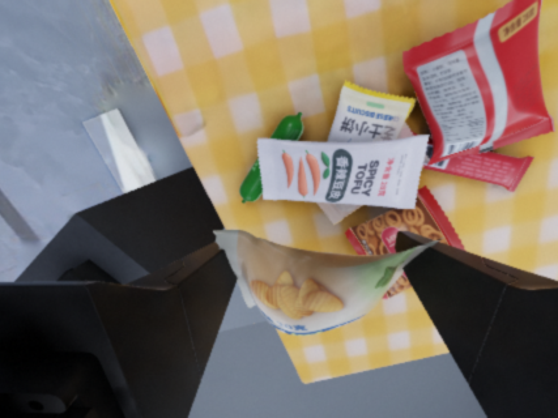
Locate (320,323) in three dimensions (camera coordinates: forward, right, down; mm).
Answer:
(105, 20, 53)

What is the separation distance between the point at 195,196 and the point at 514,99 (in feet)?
1.47

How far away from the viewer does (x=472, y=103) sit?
15.7cm

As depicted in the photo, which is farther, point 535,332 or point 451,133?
point 451,133

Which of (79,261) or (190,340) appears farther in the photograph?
(79,261)

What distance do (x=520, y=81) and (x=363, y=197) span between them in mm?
127

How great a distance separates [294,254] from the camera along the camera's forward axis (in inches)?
3.77

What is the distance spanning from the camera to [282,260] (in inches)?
3.74

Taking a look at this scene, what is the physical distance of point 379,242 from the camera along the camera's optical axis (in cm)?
19.4

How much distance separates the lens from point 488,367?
6.0 cm

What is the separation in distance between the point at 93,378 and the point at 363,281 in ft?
0.27

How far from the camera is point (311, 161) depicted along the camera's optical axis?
183mm

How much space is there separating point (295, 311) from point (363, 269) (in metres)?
0.04

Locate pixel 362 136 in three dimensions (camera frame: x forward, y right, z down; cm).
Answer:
(18.5, 7.0, -6.0)

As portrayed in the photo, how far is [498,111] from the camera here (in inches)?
6.13

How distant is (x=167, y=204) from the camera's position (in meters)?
0.37
